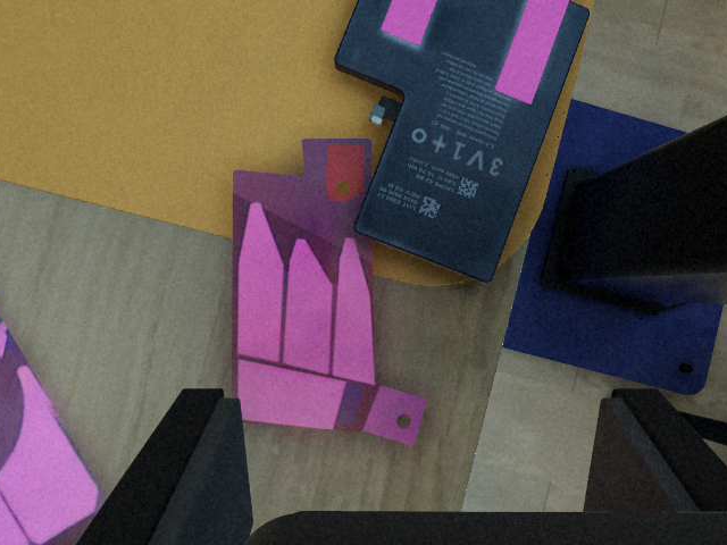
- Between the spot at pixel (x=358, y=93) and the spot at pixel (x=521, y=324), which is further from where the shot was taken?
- the spot at pixel (x=521, y=324)
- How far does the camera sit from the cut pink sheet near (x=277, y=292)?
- roughly 0.161 metres
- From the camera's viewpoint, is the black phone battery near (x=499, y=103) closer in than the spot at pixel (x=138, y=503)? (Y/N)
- N
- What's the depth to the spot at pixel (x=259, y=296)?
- roughly 0.161 metres
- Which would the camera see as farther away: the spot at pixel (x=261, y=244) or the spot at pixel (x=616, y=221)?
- the spot at pixel (x=616, y=221)
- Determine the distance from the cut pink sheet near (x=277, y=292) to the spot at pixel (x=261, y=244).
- roughly 0.014 metres
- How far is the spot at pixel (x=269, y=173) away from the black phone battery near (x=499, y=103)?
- roughly 0.070 metres
